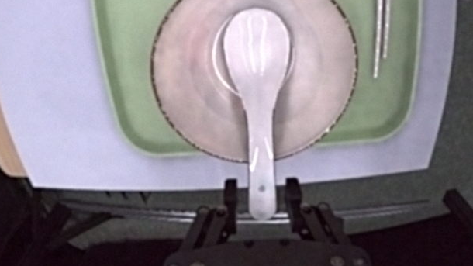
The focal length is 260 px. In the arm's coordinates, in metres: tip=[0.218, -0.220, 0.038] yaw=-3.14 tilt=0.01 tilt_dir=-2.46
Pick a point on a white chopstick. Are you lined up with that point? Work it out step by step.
White chopstick: pixel (378, 19)
Where the gripper would land: (258, 145)
Error right in the picture ~ 0.097 m
Error up in the picture ~ 0.106 m
Picture right, in the arm's axes = (cos(yaw), sin(yaw)) = (cos(-3.14), sin(-3.14)) = (-1.000, -0.002)
Picture up, in the arm's axes = (-sin(yaw), cos(yaw)) = (0.002, -1.000)
Move = error right * picture right + error up * picture up = 0.097 * (-1.000, -0.002) + 0.106 * (0.002, -1.000) = (-0.097, -0.106) m
Target = tip + move = (0.218, -0.220) + (-0.097, -0.106) = (0.121, -0.326) m
Distance to move = sqrt((-0.097)**2 + (-0.106)**2) = 0.144 m
Lined up (within 0.02 m)? 0.144 >= 0.02, so no
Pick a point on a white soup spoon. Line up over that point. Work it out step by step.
White soup spoon: pixel (267, 51)
Where the gripper would land: (258, 145)
Error right in the picture ~ 0.007 m
Error up in the picture ~ 0.078 m
Picture right, in the arm's axes = (cos(yaw), sin(yaw)) = (cos(-3.14), sin(-3.14)) = (-1.000, -0.002)
Picture up, in the arm's axes = (-sin(yaw), cos(yaw)) = (0.002, -1.000)
Move = error right * picture right + error up * picture up = 0.007 * (-1.000, -0.002) + 0.078 * (0.002, -1.000) = (-0.007, -0.078) m
Target = tip + move = (0.218, -0.220) + (-0.007, -0.078) = (0.211, -0.298) m
Distance to move = sqrt((-0.007)**2 + (-0.078)**2) = 0.078 m
Lined up before moving (within 0.02 m)? 0.078 >= 0.02, so no
